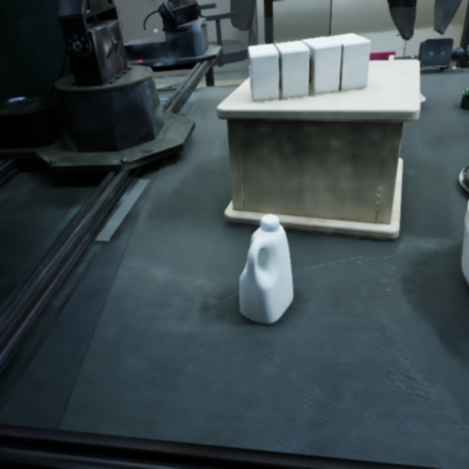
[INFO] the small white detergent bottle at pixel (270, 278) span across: 3 cm.
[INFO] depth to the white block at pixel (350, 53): 34 cm.
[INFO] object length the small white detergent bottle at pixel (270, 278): 7 cm.
